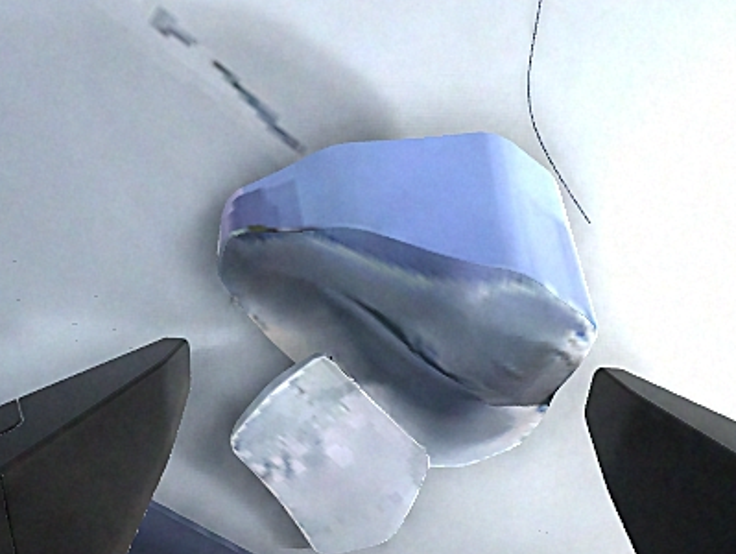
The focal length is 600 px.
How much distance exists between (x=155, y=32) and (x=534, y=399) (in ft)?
0.29

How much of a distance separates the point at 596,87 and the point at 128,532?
0.334ft

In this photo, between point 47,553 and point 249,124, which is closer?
point 47,553

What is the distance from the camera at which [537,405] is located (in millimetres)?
111

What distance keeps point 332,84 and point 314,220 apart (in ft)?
0.08

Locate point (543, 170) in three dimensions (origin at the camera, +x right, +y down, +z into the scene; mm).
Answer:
(27, -17, 98)

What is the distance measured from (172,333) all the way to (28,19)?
5.7 centimetres

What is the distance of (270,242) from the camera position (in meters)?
0.10

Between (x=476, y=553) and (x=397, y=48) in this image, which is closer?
(x=397, y=48)

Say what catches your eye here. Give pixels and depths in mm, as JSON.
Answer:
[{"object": "crumpled fabric scrap", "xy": [445, 239], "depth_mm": 87}]

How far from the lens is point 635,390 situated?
95mm

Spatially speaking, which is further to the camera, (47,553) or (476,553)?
(476,553)

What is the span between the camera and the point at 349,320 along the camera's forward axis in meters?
0.11

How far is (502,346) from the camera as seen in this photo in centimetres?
9.5

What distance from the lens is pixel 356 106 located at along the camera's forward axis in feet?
0.33

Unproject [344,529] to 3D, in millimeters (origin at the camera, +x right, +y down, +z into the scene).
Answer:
(-6, 56, 131)

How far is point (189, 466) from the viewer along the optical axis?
4.92 inches

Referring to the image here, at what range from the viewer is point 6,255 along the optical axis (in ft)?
0.34
